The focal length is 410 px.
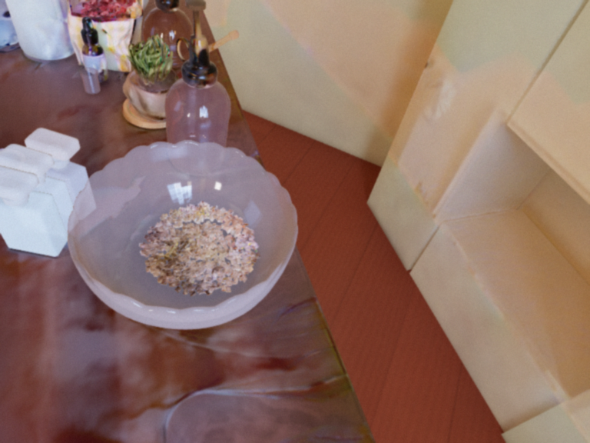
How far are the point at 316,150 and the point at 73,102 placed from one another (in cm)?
124.2

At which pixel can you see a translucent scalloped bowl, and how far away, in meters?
[217,174], 0.443 meters

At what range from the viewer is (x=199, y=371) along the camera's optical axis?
1.140 ft

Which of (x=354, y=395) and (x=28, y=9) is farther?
(x=28, y=9)

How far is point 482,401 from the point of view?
111.2 cm

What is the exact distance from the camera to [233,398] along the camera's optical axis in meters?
0.338

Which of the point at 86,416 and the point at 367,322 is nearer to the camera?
the point at 86,416

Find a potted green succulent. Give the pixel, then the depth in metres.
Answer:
(150, 61), 0.490 metres

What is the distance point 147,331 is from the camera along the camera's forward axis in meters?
0.362

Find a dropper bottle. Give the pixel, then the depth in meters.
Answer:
[90, 60], 0.562 meters

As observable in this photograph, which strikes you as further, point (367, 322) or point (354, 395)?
point (367, 322)

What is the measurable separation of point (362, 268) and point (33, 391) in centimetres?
111.6

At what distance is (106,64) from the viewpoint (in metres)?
0.581

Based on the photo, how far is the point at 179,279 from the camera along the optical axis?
1.278ft

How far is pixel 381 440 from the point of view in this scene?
100.7 centimetres

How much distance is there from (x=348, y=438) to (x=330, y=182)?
4.317 ft

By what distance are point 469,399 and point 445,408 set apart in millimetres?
78

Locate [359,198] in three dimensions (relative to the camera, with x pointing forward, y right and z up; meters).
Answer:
(1.568, 0.248, 0.087)

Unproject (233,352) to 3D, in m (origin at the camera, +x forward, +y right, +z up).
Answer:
(0.363, -0.055, -0.116)

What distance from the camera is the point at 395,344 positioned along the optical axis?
46.65 inches
